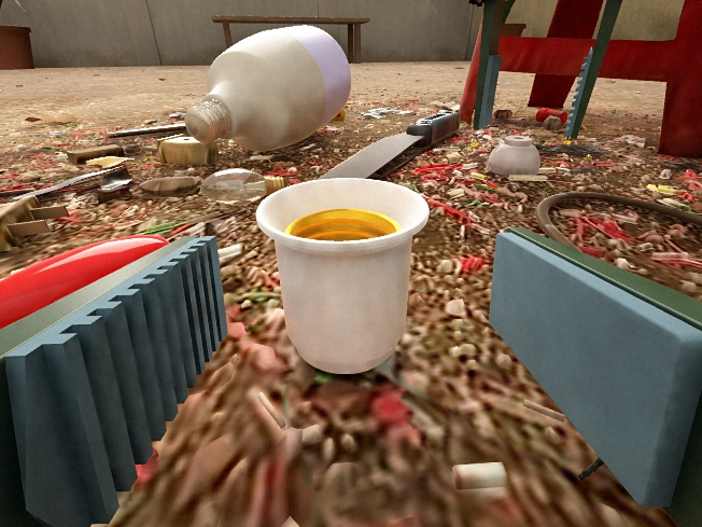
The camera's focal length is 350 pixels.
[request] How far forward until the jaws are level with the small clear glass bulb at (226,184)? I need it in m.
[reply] around 0.113 meters
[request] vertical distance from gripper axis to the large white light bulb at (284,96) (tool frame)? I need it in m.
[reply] 0.067 meters up
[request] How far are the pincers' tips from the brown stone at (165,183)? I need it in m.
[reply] around 0.178 meters
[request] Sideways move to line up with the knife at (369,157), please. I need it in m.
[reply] 0.016 meters to the right
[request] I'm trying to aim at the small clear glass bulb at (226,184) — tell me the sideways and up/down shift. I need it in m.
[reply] 0.065 meters to the left, then 0.011 meters up
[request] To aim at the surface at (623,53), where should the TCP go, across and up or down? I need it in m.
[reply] 0.232 meters to the right, then 0.106 meters up
